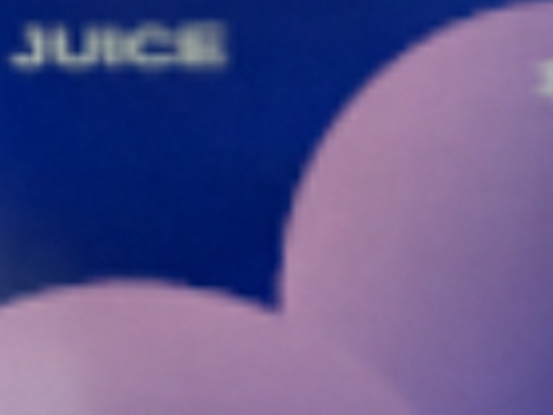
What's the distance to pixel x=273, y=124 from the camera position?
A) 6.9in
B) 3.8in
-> B
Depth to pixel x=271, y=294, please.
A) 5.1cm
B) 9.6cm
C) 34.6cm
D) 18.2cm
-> B
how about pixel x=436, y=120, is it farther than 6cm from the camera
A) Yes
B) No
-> A
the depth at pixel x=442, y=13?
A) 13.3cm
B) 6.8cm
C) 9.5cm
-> C
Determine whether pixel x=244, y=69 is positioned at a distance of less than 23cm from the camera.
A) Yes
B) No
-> A
